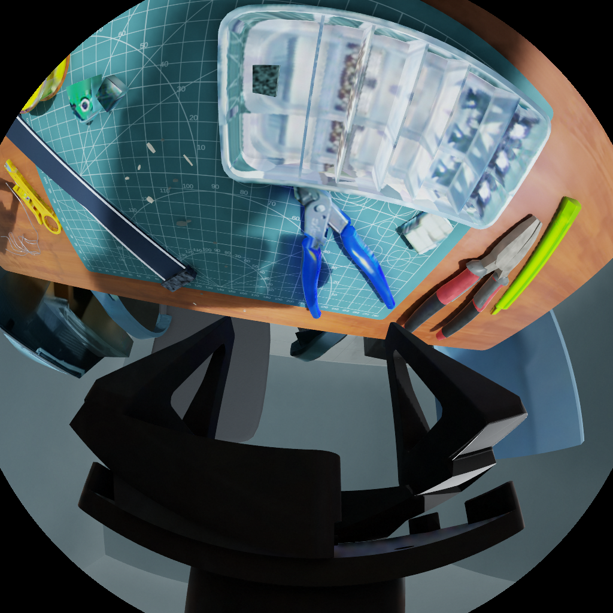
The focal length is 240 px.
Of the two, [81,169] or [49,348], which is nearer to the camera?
[81,169]

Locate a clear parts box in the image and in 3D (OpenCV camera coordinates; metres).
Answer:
(333, 89), at (0.011, -0.084, 0.065)

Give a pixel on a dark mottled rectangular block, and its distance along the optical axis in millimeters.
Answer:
(268, 87), 62 millimeters

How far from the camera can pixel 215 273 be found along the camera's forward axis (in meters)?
0.17

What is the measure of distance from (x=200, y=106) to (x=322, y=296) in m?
0.16

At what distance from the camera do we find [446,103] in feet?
0.18

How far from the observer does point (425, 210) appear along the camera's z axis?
90 millimetres

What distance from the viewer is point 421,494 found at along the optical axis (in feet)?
0.21

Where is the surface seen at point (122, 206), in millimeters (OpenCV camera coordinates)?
(-120, -65, 113)

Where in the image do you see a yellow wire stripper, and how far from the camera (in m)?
(60, 228), 0.117 m

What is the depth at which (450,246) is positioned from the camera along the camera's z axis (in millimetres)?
136

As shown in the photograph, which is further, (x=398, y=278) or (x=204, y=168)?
(x=398, y=278)

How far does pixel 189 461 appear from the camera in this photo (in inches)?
1.47

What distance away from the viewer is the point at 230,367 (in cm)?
66.6

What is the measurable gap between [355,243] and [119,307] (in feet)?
1.80

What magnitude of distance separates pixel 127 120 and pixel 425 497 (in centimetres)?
21.2

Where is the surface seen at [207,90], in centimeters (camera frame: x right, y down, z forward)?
(-4.2, -9.1, 6.5)

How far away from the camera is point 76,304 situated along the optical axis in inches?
16.99

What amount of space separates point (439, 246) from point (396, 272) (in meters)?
0.04

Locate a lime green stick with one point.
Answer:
(562, 221)

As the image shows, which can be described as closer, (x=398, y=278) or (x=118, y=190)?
(x=118, y=190)

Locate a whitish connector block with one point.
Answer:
(415,231)

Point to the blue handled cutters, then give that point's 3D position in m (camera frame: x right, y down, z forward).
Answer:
(319,218), at (0.007, -0.047, 0.122)
